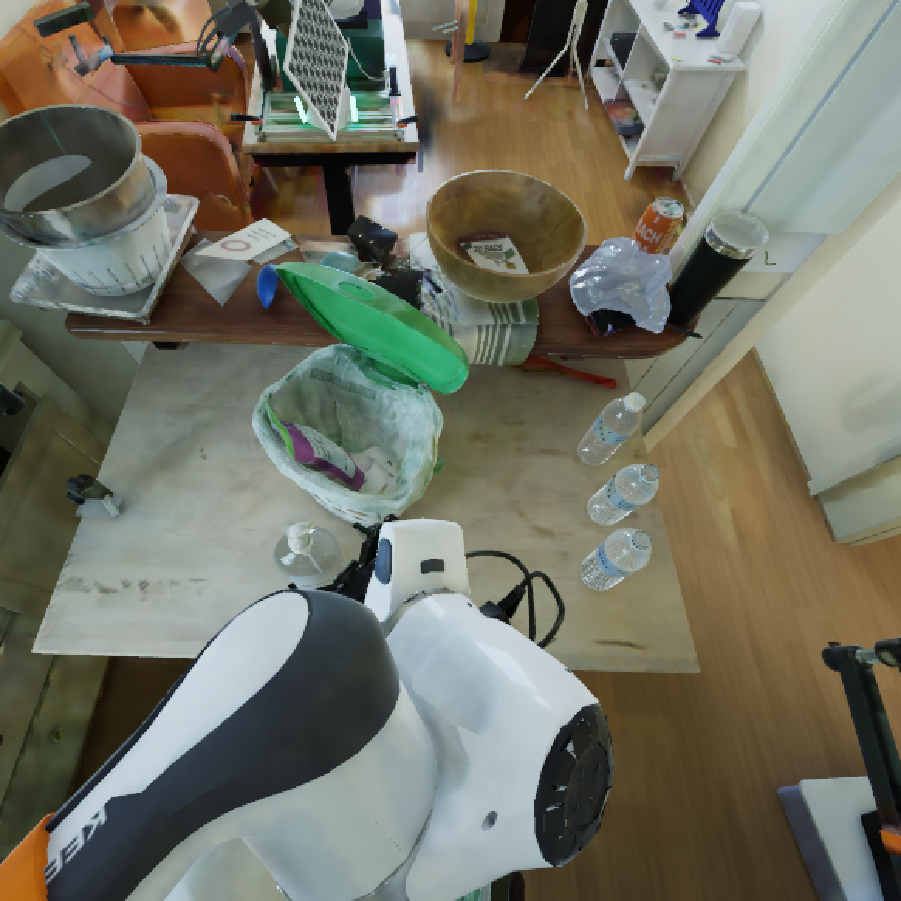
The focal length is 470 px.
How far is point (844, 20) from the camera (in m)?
0.556
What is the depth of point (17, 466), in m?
1.114
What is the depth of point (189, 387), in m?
0.975
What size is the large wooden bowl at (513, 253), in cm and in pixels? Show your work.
Real span ≈ 27.5 cm
Opposite edges: (429, 236), (586, 236)
Span in pixels = 586 - 429 = 157 px
